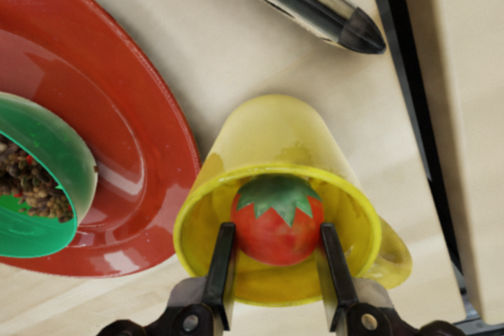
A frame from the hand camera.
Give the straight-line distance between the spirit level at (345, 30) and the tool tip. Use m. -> 0.098
